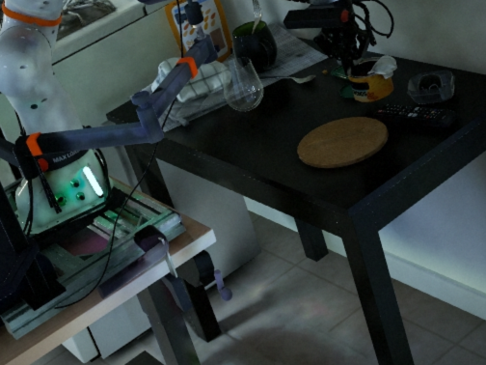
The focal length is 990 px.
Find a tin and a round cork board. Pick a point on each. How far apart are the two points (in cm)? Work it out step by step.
Tin: at (368, 84), depth ≈ 204.3 cm
Round cork board: at (348, 148), depth ≈ 196.2 cm
Difference across the image ≈ 14.2 cm
Depth difference = 204.3 - 196.2 = 8.1 cm
Total distance = √(difference across the image² + depth difference²) = √(14.2² + 8.1²) = 16.3 cm
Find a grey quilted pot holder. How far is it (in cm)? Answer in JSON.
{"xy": [187, 109], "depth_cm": 235.8}
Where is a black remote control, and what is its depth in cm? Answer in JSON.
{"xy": [393, 115], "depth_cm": 199.8}
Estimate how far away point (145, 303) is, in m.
2.250
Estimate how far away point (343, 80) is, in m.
2.256
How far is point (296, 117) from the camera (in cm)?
217.2
